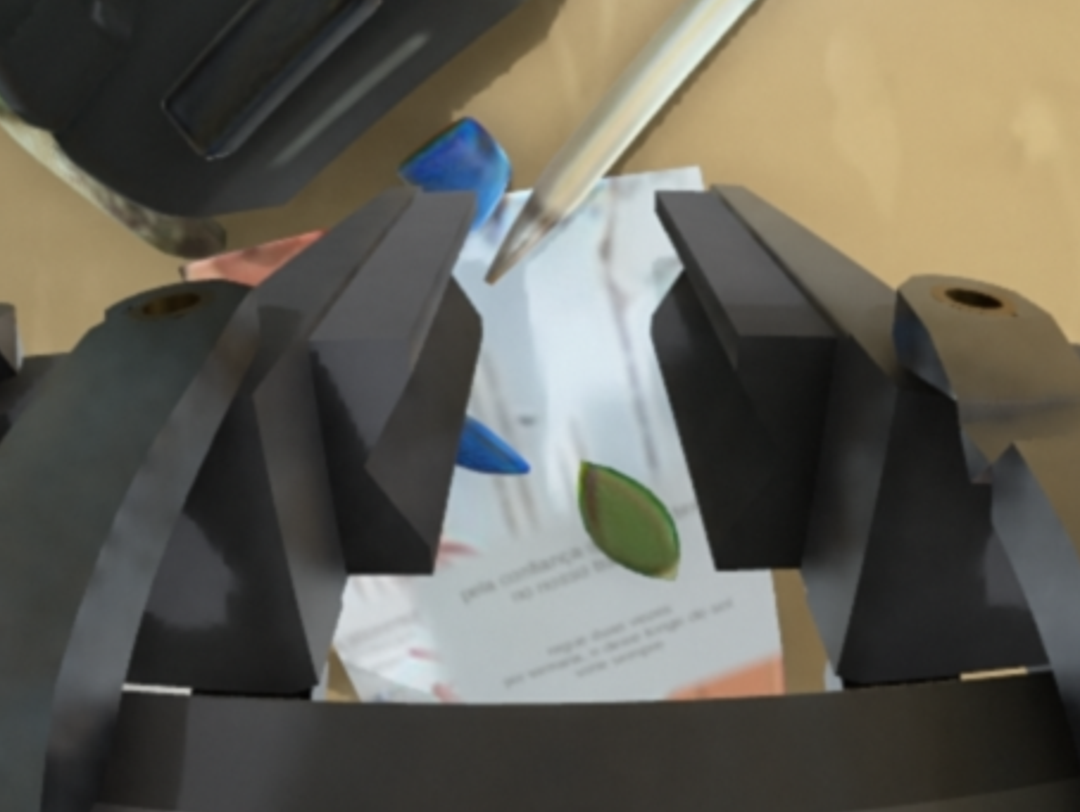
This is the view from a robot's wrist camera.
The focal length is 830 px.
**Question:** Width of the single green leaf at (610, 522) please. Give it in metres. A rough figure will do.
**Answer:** 0.02

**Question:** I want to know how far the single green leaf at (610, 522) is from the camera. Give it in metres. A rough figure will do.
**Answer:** 0.17

